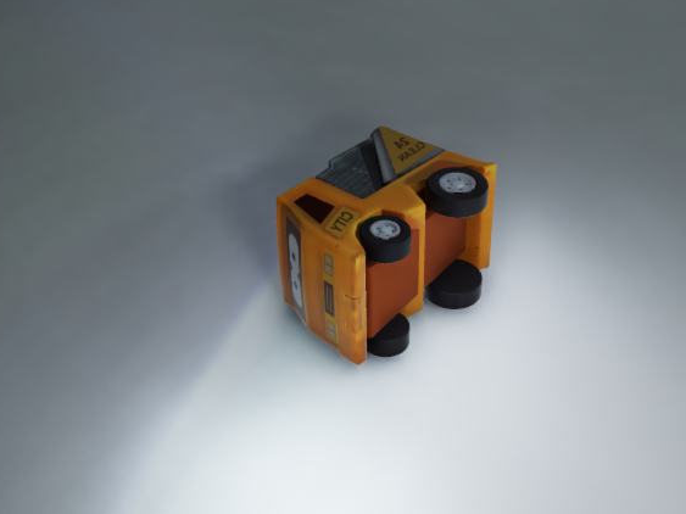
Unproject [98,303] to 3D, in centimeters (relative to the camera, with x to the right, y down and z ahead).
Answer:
(-5.3, 1.0, 20.9)

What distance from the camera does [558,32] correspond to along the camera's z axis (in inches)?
12.23

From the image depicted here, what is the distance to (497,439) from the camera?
7.18 inches

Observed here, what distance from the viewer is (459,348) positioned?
0.20 m

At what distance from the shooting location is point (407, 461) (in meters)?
0.18

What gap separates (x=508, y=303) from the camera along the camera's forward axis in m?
0.21

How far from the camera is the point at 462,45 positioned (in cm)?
30.3

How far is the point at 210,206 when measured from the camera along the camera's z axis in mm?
237

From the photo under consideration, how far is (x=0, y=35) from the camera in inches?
12.16

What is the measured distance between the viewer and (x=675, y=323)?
20.7 cm

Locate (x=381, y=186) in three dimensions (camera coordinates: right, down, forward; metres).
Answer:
(0.008, -0.014, 0.197)

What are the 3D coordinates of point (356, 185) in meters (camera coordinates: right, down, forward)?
(0.003, -0.015, 0.198)

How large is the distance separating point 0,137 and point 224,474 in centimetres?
13.4

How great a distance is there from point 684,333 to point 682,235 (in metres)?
0.03
